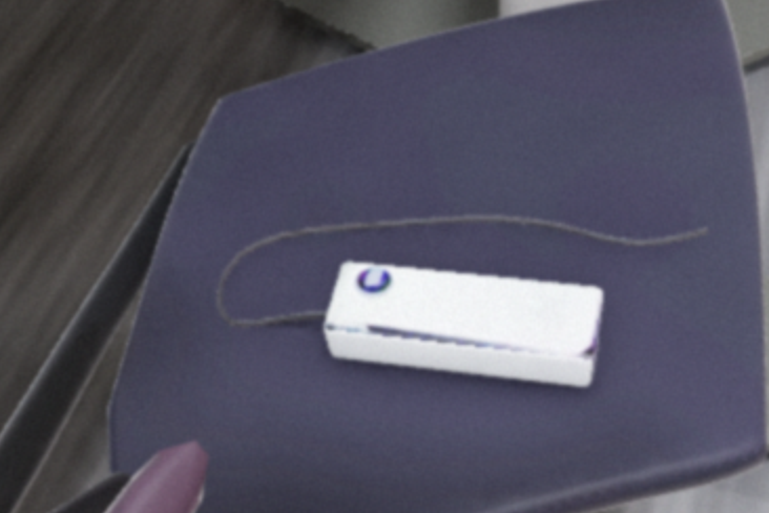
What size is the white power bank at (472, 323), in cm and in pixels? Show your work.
Real span ≈ 15.4 cm
Edge pixels: (329, 306), (598, 338)
Span in pixels = √((598 − 329)² + (338 − 306)²) = 271 px
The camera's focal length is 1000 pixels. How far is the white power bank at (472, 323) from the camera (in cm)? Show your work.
Distance from the camera = focal length × real span / span in pixels = 1000 × 15.4 / 271 = 56.8 cm
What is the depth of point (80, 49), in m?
1.47
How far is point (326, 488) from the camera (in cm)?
55.4
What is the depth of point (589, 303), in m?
0.57
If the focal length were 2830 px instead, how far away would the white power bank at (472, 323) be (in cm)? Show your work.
Distance from the camera = focal length × real span / span in pixels = 2830 × 15.4 / 271 = 160.8 cm
